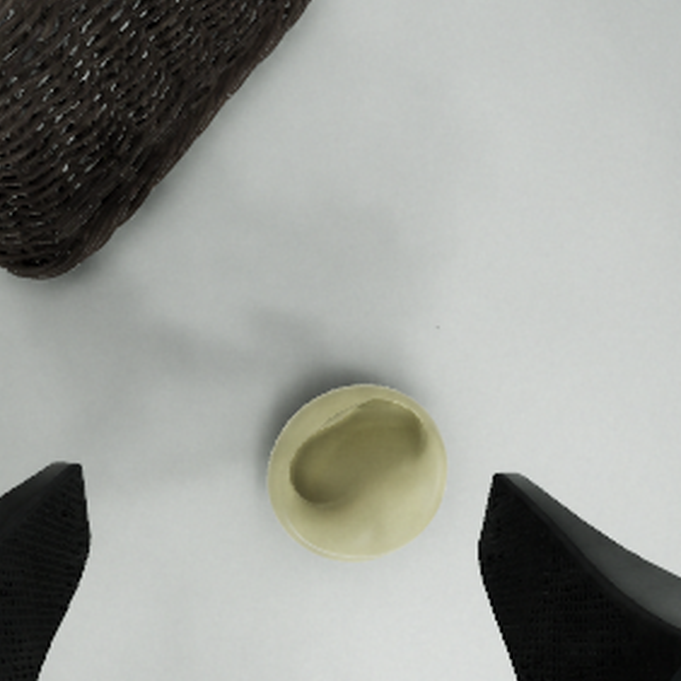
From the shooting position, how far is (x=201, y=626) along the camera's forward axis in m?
0.21

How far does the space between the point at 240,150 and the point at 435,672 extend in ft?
0.72

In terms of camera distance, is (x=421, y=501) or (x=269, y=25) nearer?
(x=421, y=501)

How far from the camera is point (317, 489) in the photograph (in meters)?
0.20

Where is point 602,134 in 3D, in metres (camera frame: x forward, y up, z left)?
(0.249, 0.093, -0.119)

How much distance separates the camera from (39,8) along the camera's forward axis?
136mm

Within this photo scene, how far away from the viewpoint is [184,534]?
0.21 meters

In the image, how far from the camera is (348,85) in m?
0.24

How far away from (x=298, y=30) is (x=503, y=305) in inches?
5.67

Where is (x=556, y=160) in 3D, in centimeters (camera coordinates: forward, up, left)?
(24.4, 7.7, -9.3)

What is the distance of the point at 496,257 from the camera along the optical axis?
236mm

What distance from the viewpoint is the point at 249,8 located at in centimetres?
21.4

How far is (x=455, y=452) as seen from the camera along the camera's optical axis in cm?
22.6

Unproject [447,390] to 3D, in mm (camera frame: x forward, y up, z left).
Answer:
(228, -18, -41)

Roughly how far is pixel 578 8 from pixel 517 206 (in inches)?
4.69

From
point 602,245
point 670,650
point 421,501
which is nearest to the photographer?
point 670,650

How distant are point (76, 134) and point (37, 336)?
83 mm

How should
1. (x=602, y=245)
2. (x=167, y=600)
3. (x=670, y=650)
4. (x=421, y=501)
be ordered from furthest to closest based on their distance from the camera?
(x=602, y=245) → (x=167, y=600) → (x=421, y=501) → (x=670, y=650)

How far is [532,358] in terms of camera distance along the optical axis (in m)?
0.23

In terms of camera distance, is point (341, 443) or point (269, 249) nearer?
point (341, 443)

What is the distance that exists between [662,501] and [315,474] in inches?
6.03

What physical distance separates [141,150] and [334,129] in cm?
7.7
